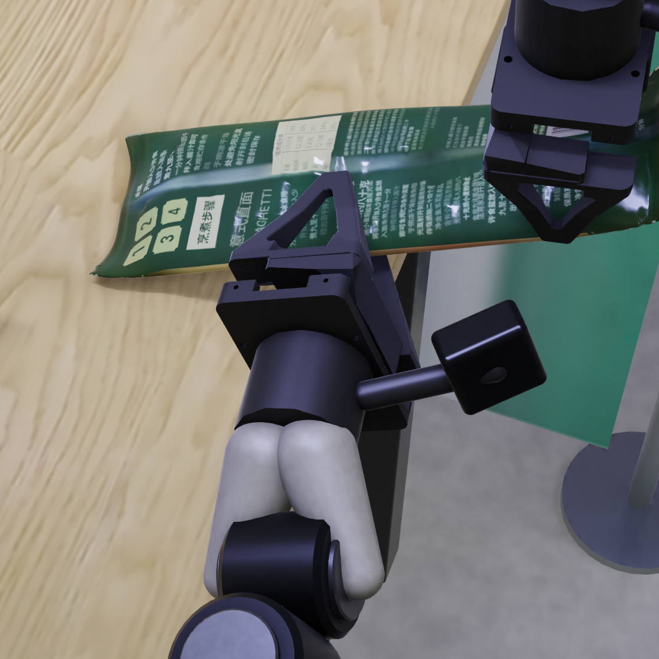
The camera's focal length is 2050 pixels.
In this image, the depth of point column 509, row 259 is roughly 1.471 m.
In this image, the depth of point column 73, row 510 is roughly 1.007 m.
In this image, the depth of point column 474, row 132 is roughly 1.025 m.
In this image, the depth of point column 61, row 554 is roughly 0.993 m.
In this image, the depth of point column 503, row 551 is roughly 1.826 m.
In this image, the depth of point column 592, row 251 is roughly 1.429 m.
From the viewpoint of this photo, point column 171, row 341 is 1.062 m away.
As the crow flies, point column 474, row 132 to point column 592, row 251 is 0.422 m.
